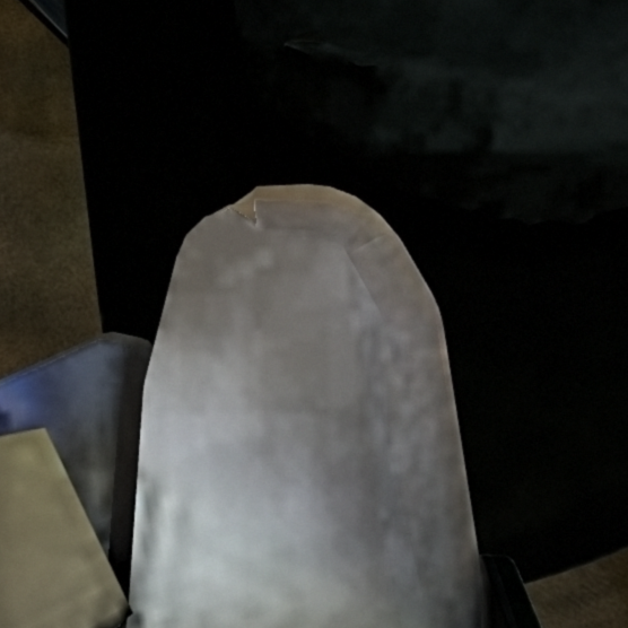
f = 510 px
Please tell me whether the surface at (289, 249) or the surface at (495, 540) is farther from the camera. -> surface at (495, 540)
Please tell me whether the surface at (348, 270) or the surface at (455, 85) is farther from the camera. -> surface at (455, 85)
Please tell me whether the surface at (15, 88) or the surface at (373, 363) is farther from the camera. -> surface at (15, 88)
